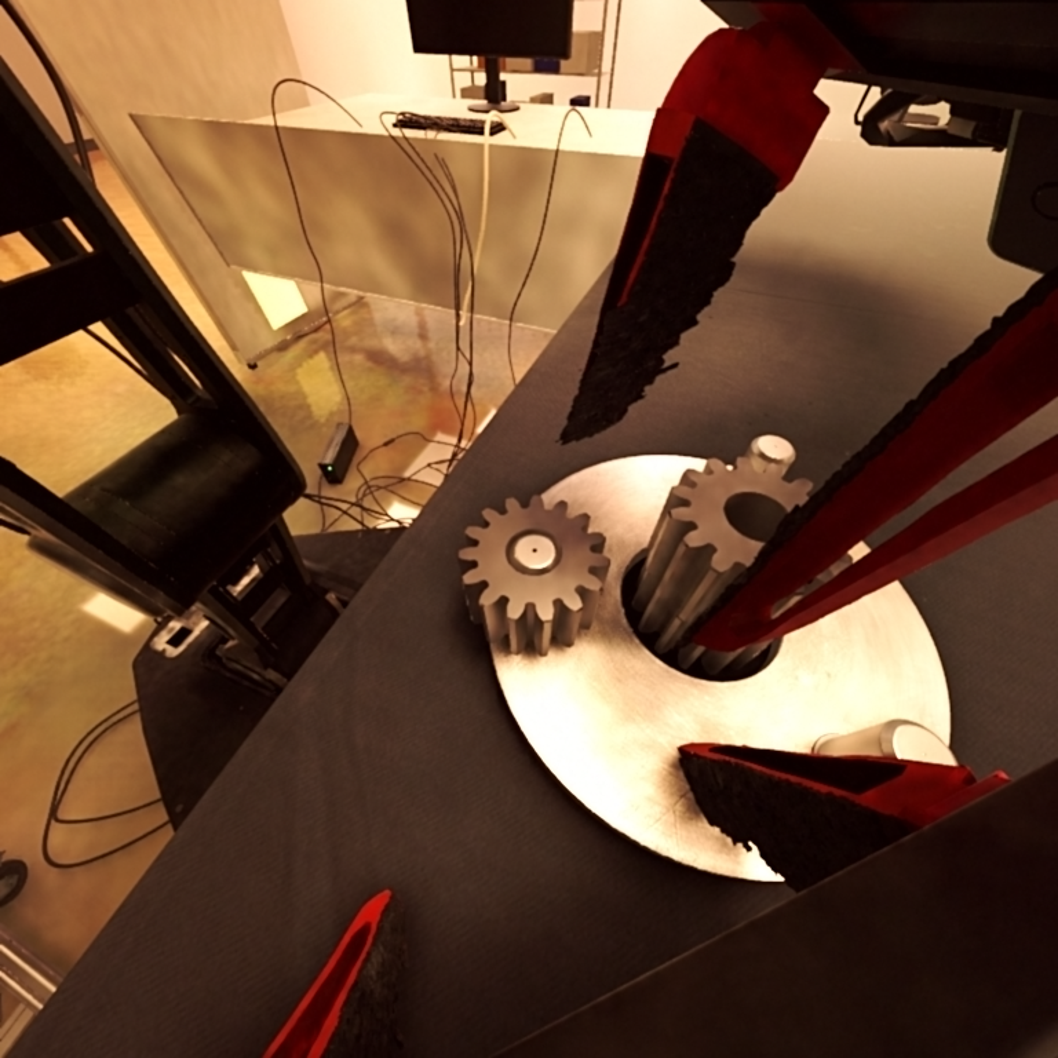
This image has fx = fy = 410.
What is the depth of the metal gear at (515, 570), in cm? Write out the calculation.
Real size ≈ 4.0 cm
Endpoints: (457, 553), (600, 596)
Size in pixels = √((600 - 457)² + (596 - 553)²) = 149 px
Depth = focal length × real size / size in pixels = 410 × 4.0 / 149 = 11.0 cm
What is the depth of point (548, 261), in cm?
109.3
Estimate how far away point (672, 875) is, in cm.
9.7
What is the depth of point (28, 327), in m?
0.24
